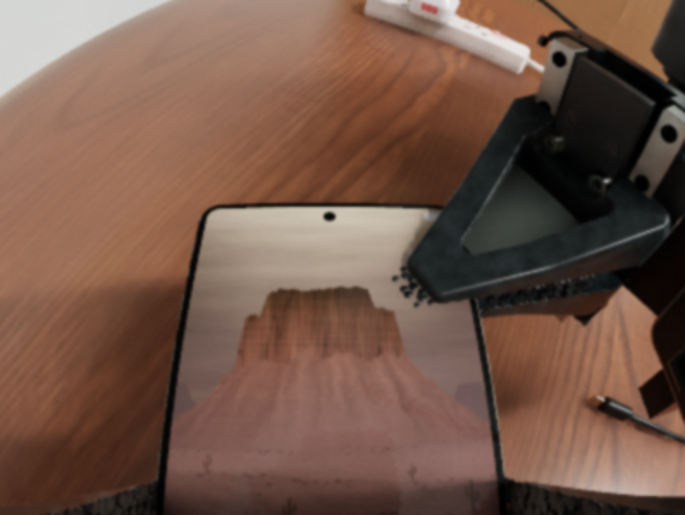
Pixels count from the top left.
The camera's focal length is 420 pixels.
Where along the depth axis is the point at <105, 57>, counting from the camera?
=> Around 335 millimetres
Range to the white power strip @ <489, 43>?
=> Around 426 millimetres
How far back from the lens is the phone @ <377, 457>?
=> Around 81 millimetres
